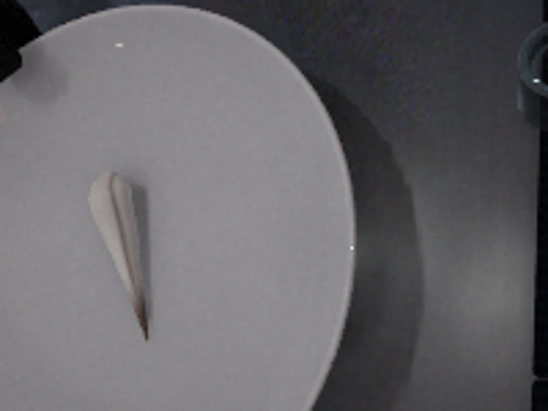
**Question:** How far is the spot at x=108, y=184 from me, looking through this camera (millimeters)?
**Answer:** 383 mm

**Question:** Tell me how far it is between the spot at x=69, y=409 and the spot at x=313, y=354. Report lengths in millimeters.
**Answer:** 170 mm

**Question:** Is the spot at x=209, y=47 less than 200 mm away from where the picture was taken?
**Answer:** no

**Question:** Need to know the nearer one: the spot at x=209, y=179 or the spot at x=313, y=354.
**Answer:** the spot at x=313, y=354

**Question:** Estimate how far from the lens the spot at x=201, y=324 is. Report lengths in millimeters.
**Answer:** 356 mm

